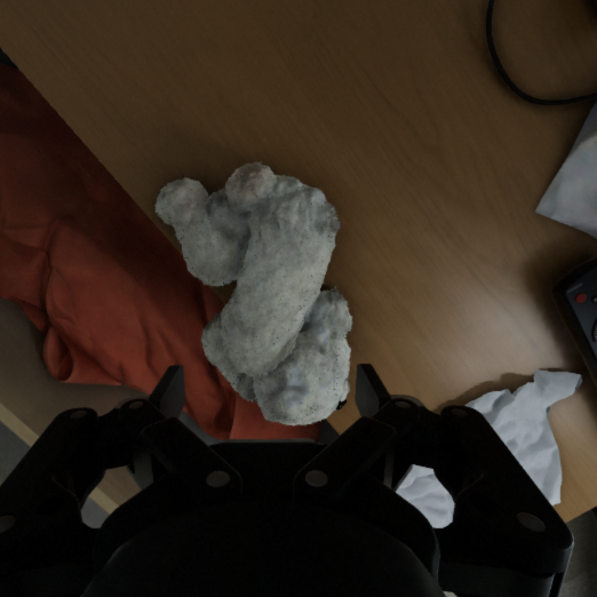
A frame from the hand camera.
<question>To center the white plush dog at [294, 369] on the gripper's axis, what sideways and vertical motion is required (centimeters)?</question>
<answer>right 1.6 cm and down 2.0 cm</answer>
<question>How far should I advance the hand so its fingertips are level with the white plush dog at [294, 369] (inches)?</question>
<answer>1.8 in</answer>
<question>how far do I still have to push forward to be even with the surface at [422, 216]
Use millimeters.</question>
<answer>104 mm</answer>
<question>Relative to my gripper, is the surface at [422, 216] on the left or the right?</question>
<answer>right</answer>
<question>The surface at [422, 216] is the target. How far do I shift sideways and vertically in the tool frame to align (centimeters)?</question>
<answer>right 11.3 cm and up 7.7 cm</answer>
